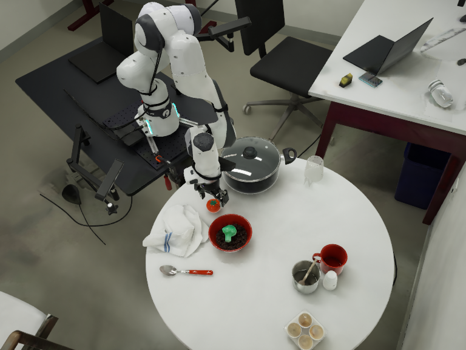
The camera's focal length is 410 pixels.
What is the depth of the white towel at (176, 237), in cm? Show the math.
Physical size ≈ 20.1 cm
Edges: (166, 252), (195, 211)
Size in pixels = √((195 − 166)² + (252 − 211)²) = 50 px
Distance = focal length × physical size ÷ size in pixels = 410 × 20.1 ÷ 50 = 164.8 cm
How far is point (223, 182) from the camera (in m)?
1.737
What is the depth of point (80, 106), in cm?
208.7
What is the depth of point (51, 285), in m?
2.314
